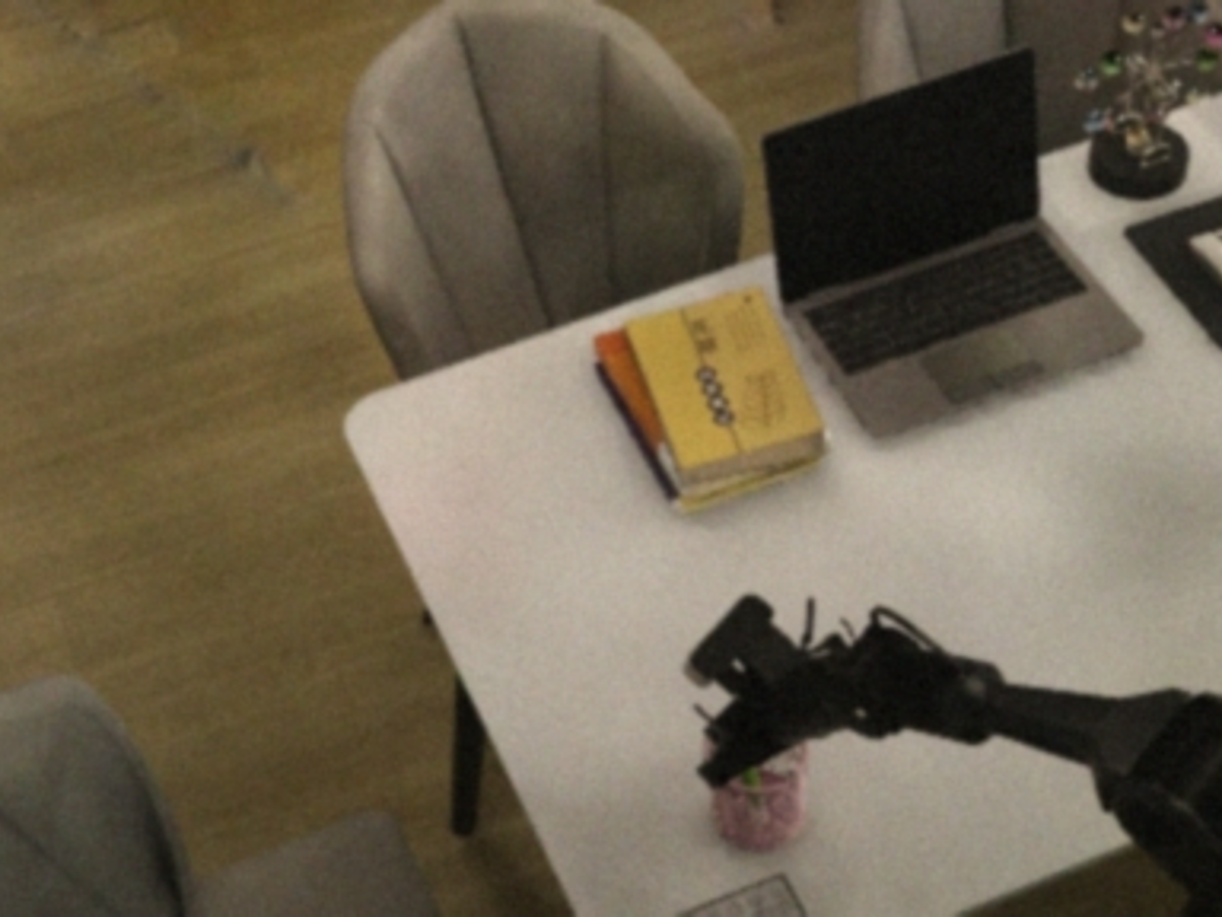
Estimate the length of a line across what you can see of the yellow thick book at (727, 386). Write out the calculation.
Actual size ~ 14.7 cm
Edge pixels: (652, 416), (795, 360)
Apparent size = sqrt((795 - 652)**2 + (416 - 360)**2) = 154 px
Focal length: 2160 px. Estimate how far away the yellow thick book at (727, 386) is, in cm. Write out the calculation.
Depth = focal length * actual size / apparent size = 2160 * 14.7 / 154 = 206.2 cm
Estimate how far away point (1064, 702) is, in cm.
139.0
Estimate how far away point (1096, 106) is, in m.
2.49
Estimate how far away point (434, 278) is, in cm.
240.1
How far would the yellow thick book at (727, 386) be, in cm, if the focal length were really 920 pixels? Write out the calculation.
Depth = focal length * actual size / apparent size = 920 * 14.7 / 154 = 87.8 cm
